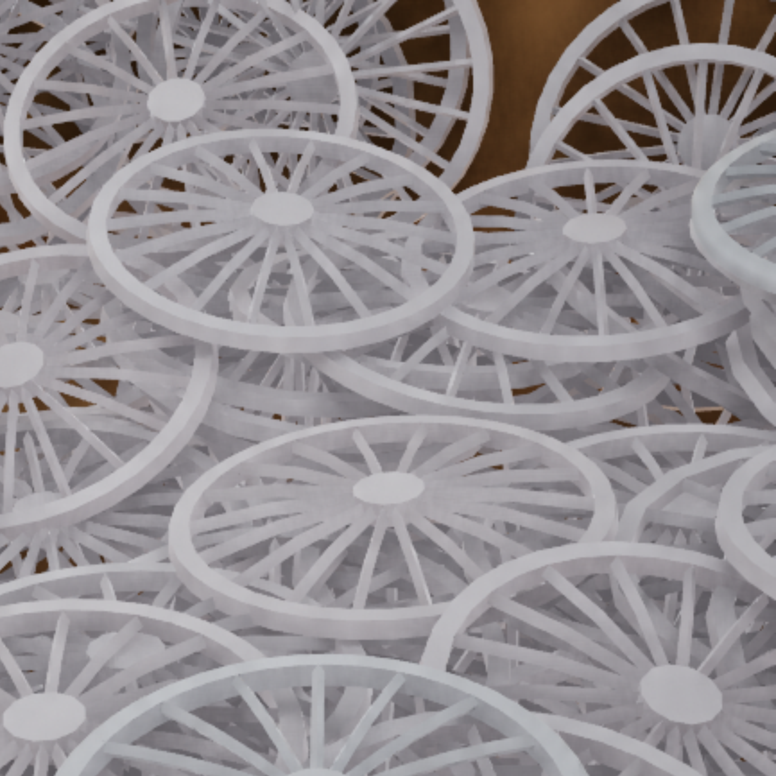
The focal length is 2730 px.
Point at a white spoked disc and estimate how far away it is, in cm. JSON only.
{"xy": [323, 214], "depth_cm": 36.2}
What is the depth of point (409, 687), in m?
0.268
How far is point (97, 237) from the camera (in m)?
0.360
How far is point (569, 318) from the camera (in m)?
0.358
